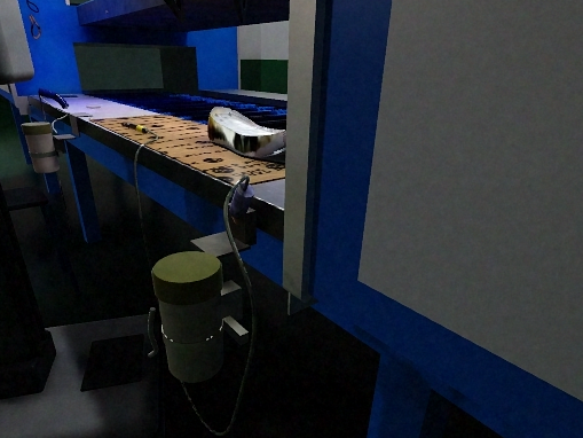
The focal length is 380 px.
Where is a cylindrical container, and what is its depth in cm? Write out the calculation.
Position in the image: (205, 303)
Endpoints: (190, 251), (213, 376)
Size in the image = sqrt((213 - 190)**2 + (376 - 251)**2) = 127 px
Actual size ~ 15.0 cm
Depth = focal length * actual size / size in the image = 380 * 15.0 / 127 = 44.9 cm
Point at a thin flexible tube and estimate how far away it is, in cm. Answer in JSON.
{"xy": [237, 257], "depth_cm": 34.6}
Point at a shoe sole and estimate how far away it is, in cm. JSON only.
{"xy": [237, 125], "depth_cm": 75.5}
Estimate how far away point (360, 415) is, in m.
1.172
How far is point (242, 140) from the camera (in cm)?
66.6
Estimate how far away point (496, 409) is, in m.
0.239
